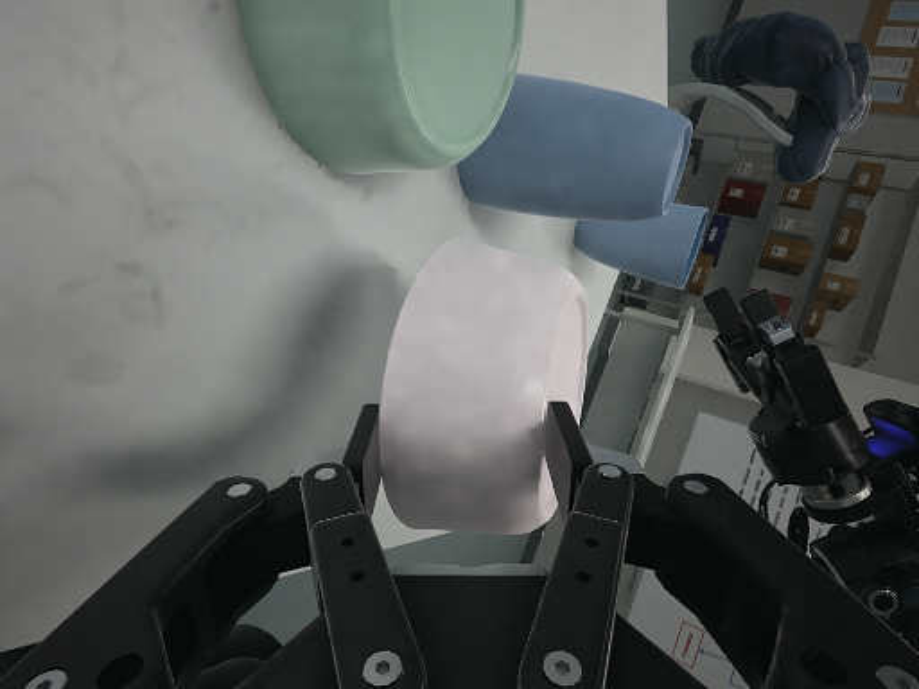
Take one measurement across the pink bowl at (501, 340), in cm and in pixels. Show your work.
Physical span ≈ 9.7 cm
Edges: (462, 530), (502, 249)
Span in pixels = √((502 - 462)² + (530 - 249)²) = 284 px
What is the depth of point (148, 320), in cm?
16.2
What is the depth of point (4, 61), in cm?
11.5
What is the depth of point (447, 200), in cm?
29.2
